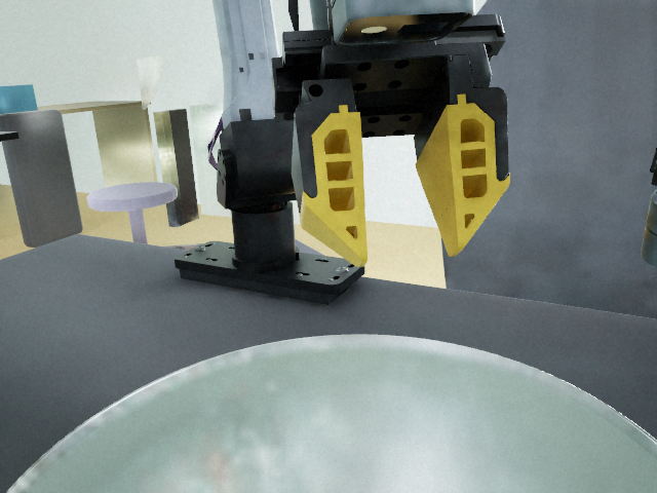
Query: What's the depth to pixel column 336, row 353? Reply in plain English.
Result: Pixel column 336, row 353 is at a depth of 10.2 inches.
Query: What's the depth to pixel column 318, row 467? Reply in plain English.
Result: Pixel column 318, row 467 is at a depth of 10.0 inches.
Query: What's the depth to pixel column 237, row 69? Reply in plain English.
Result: Pixel column 237, row 69 is at a depth of 19.5 inches.
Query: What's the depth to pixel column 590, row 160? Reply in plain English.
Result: Pixel column 590, row 160 is at a depth of 31.3 inches.
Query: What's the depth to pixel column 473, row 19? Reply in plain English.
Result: Pixel column 473, row 19 is at a depth of 9.5 inches.
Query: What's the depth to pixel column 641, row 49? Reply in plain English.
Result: Pixel column 641, row 49 is at a depth of 29.5 inches.
